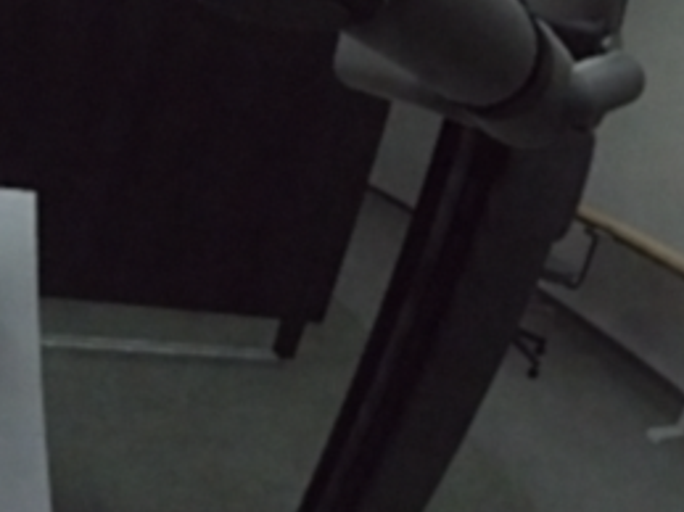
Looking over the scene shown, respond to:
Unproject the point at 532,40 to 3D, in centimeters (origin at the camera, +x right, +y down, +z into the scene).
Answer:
(9.1, -9.9, 26.0)

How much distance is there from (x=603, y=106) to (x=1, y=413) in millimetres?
409

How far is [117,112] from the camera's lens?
5.293 feet

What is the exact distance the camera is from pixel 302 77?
1833 millimetres

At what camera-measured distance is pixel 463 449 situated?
5.785 feet

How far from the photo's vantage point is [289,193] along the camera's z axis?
1.997 metres

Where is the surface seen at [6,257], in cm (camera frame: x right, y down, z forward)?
(-33.7, -0.5, 53.8)

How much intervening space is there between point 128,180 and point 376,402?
1.354 m

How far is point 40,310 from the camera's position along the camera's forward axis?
5.557ft

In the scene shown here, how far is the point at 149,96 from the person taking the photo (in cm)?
165.3

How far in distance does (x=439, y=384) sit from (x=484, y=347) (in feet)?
0.193

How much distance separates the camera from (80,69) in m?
1.497

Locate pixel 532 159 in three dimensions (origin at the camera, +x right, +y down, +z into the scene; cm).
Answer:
(17.4, -8.8, 52.5)

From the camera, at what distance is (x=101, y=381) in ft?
4.775

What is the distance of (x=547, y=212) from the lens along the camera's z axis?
1.827ft
